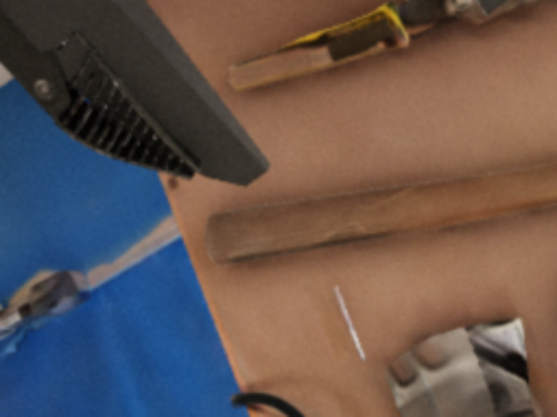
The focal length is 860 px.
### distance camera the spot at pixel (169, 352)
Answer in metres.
~1.36m

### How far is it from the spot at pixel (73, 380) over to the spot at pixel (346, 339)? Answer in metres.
~1.03m

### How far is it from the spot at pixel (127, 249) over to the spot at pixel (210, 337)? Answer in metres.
~0.20m

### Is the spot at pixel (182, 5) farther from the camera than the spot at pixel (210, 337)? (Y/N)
N

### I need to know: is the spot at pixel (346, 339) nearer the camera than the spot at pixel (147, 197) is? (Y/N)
Y

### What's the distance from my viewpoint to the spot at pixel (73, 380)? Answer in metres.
~1.43m

